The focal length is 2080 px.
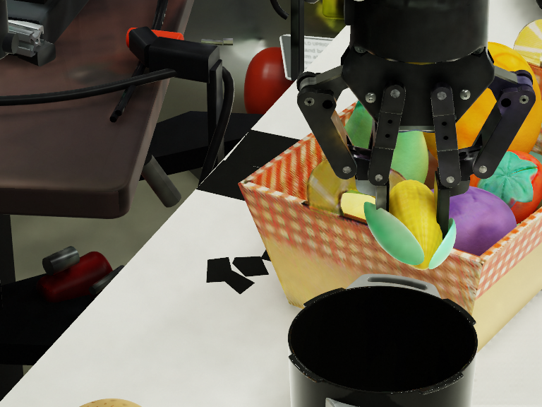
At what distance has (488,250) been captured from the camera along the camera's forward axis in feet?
4.193

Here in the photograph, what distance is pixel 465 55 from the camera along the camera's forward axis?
1114 mm

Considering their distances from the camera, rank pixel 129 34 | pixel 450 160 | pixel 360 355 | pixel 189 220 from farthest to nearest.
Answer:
pixel 129 34
pixel 189 220
pixel 360 355
pixel 450 160

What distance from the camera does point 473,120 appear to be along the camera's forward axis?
1.408m

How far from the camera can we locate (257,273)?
56.67 inches

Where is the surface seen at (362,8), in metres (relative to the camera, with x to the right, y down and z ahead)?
(0.049, -0.104, 1.113)

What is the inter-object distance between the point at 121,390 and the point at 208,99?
1.175ft

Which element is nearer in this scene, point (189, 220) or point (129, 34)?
point (189, 220)

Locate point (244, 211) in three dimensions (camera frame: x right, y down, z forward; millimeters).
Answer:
(-19, 6, 1511)

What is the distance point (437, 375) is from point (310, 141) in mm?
205

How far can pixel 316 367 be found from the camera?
1278 millimetres

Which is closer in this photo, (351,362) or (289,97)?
(351,362)

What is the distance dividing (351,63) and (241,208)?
390mm

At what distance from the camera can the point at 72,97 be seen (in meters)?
1.597

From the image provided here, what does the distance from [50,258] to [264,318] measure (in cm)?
34.6

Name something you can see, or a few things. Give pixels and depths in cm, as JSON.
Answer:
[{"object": "yellow corn", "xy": [397, 227], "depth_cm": 117.2}]

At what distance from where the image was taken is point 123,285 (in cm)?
142.8

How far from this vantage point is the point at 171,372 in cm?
133.9
